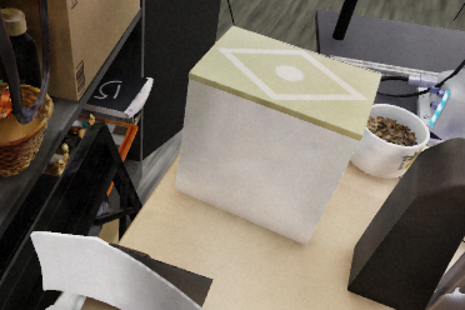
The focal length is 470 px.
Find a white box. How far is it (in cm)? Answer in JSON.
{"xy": [243, 136], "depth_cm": 43.9}
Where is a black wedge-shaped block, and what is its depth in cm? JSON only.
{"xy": [443, 174], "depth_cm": 35.1}
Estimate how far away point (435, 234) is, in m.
0.369
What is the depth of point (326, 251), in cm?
48.6
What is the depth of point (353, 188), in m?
0.556
